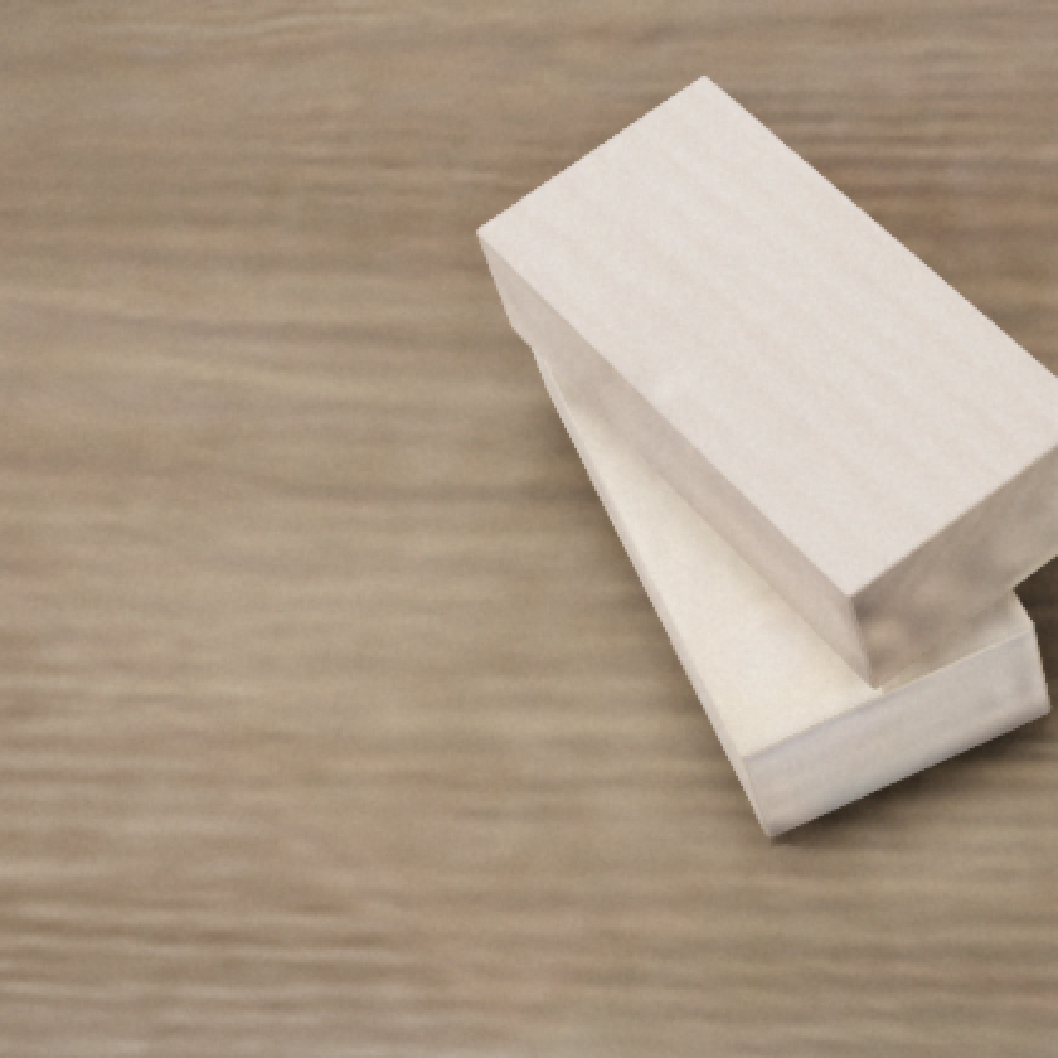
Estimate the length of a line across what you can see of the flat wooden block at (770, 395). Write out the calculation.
Real size ≈ 3.1 cm
Edge pixels: (675, 491), (911, 254)
Size in pixels = √((911 - 675)² + (491 - 254)²) = 334 px
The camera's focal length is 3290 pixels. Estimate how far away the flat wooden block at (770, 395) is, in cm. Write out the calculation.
Depth = focal length · real size / size in pixels = 3290 · 3.1 / 334 = 30.5 cm
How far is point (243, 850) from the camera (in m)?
0.317
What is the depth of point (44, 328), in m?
0.366
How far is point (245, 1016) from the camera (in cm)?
30.5
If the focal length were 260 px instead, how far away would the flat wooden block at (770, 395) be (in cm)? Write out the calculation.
Depth = focal length · real size / size in pixels = 260 · 3.1 / 334 = 2.4 cm
